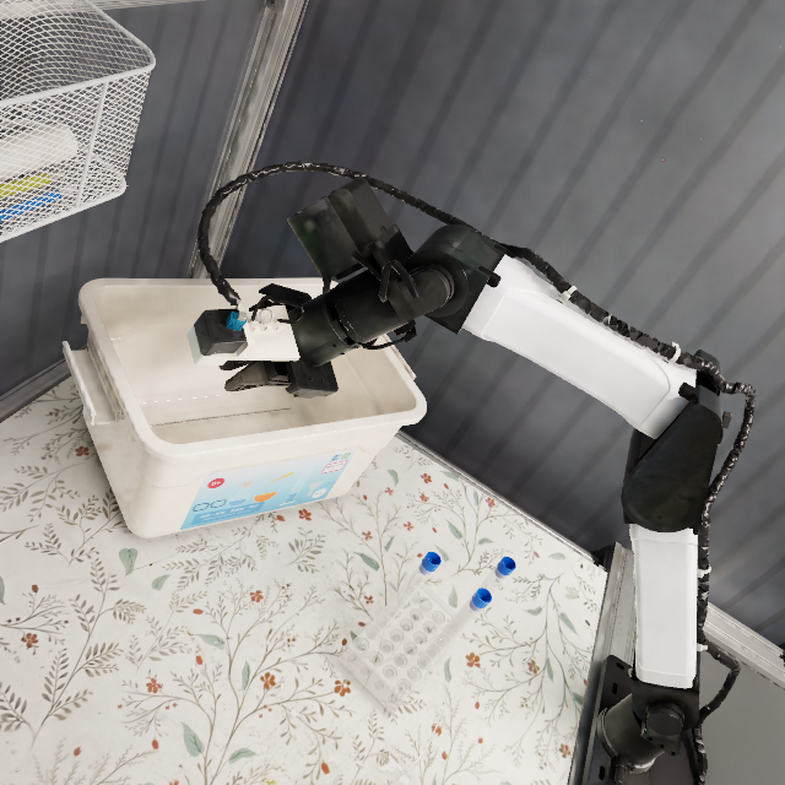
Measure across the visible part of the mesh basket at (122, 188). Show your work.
Physical size ≈ 14.8 cm
Edge pixels: (77, 3), (77, 212)
Size in pixels = 212 − 3 = 209 px
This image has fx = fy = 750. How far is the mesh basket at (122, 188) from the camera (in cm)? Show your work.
Distance = focal length × physical size / size in pixels = 750 × 14.8 / 209 = 53.1 cm
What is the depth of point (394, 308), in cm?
60.9
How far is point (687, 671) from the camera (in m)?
0.71
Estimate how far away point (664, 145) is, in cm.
80.1
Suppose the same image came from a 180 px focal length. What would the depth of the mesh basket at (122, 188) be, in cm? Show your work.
Distance = focal length × physical size / size in pixels = 180 × 14.8 / 209 = 12.7 cm
